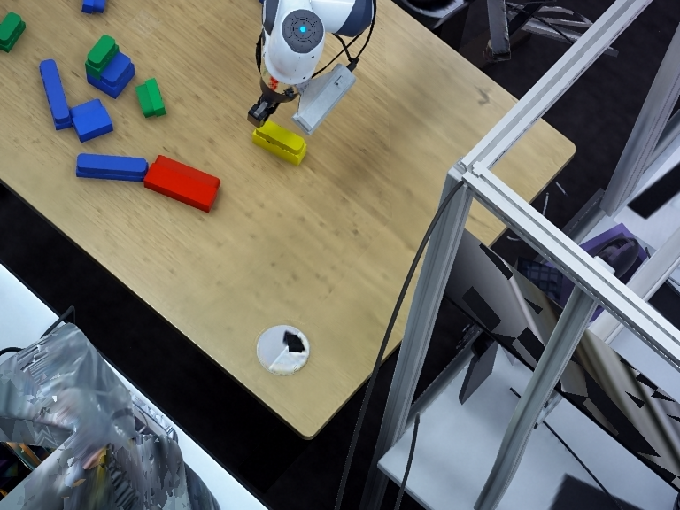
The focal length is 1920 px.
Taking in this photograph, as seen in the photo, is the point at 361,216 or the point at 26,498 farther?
the point at 361,216

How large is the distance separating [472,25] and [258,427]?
1111mm

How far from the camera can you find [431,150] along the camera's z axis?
352.2 cm

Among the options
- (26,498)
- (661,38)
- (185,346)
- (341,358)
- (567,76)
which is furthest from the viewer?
(661,38)

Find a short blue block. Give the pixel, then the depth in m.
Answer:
[87, 113], 3.474 m

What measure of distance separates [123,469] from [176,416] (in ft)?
3.768

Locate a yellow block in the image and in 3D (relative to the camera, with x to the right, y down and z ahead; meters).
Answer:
(289, 150), at (-0.092, -0.189, 3.454)

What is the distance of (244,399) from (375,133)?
853 millimetres

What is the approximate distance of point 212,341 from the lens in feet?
11.005

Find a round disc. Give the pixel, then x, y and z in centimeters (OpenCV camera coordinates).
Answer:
(270,350), at (-12.1, 16.6, 335.2)

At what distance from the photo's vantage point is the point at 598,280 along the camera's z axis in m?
2.347

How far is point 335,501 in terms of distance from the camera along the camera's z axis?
4.060m

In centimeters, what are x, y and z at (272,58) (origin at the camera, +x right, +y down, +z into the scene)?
(-11.1, -32.3, 315.8)

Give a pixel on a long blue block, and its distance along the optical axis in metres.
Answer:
(122,172), 3.432 metres

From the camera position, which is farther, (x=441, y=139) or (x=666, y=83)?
(x=441, y=139)

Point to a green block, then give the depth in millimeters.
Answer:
(149, 107), 3490 millimeters

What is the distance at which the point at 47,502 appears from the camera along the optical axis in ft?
9.424

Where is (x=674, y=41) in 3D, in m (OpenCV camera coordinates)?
(0.522, -0.334, 2.998)

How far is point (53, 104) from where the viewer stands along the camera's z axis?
136.52 inches

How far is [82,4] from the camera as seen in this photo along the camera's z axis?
3.576 meters

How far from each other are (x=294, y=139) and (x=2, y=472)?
2.690ft

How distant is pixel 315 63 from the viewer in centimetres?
315.5

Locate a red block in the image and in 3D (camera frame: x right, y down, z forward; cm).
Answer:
[181,183], at (-28.4, -12.7, 343.2)
